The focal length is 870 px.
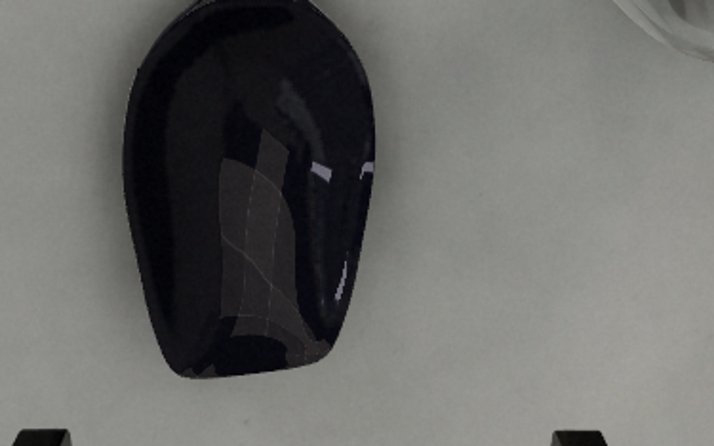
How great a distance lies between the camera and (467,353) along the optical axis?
10.67 inches

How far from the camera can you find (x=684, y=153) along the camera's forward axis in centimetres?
25.0

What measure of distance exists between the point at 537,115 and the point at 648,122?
3.6 centimetres

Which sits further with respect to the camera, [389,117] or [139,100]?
[389,117]

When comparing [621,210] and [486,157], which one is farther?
[621,210]

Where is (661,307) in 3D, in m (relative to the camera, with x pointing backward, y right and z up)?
(-0.291, 0.101, -0.028)

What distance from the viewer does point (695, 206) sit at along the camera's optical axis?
0.266 metres

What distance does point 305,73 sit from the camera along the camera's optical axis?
18.5 cm

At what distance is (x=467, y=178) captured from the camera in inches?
8.96

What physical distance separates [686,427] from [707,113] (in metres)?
0.154

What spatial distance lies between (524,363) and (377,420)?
52mm

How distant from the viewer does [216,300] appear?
0.199m

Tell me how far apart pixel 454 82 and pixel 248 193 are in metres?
0.056

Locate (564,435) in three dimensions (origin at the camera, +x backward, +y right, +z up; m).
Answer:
(-0.126, 0.030, -0.031)

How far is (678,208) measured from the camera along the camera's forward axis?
26.4cm

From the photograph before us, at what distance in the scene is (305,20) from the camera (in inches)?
6.88

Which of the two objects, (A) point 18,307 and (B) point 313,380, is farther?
(B) point 313,380
